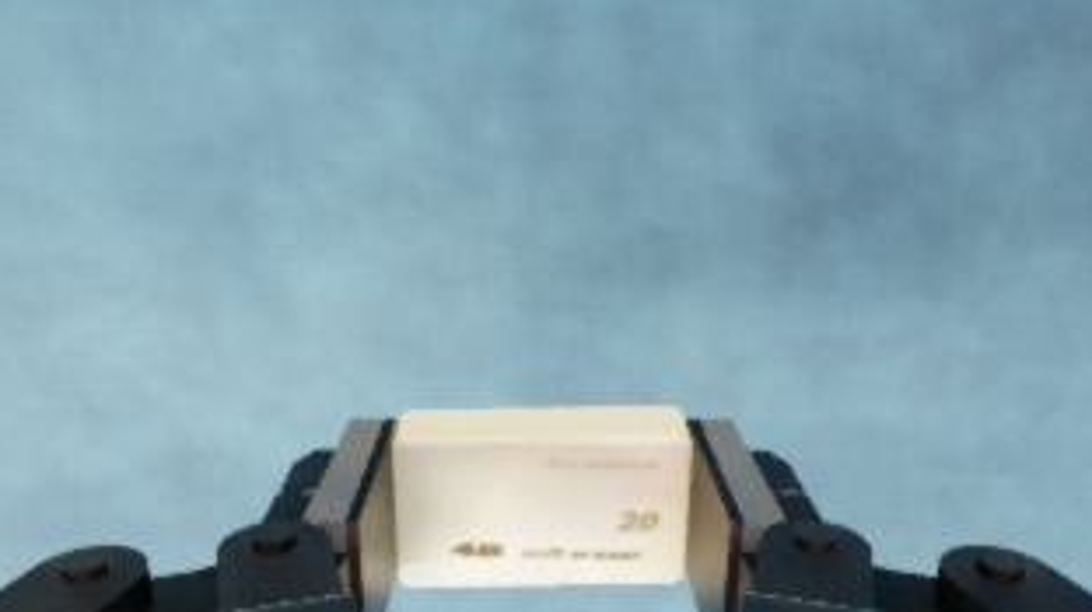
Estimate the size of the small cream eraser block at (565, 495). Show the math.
True span: about 4.3 cm
Edges: (395, 499), (689, 493)
Span in pixels = sqrt((689 - 395)^2 + (499 - 493)^2) = 294 px
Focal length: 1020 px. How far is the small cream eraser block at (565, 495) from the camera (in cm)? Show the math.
Depth = focal length * true span / span in pixels = 1020 * 4.3 / 294 = 14.9 cm
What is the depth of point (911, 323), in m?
0.23
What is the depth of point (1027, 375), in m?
0.24
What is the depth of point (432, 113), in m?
0.21
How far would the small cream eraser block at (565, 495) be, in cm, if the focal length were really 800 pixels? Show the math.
Depth = focal length * true span / span in pixels = 800 * 4.3 / 294 = 11.7 cm
